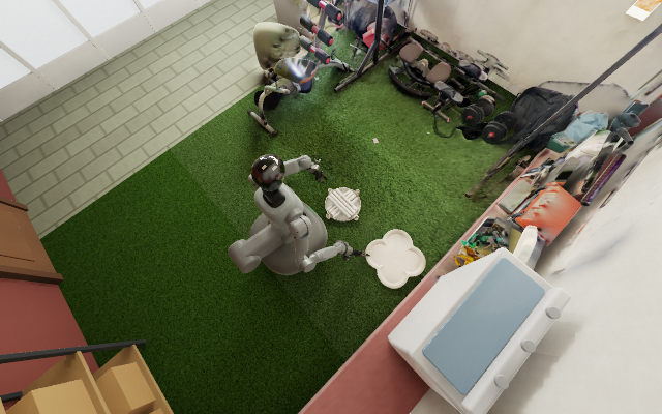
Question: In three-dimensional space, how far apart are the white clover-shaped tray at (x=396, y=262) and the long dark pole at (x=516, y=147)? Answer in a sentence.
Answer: distance from the white clover-shaped tray at (x=396, y=262) to the long dark pole at (x=516, y=147) is roughly 1.41 m

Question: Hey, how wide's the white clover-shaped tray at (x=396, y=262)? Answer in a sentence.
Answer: The width across the white clover-shaped tray at (x=396, y=262) works out to 0.37 m.

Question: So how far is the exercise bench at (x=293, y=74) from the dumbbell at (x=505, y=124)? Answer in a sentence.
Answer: Measured point to point, the exercise bench at (x=293, y=74) and the dumbbell at (x=505, y=124) are 2.07 m apart.

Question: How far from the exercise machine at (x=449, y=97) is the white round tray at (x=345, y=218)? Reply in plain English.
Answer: Straight-line distance, the white round tray at (x=345, y=218) to the exercise machine at (x=449, y=97): 1.53 m.

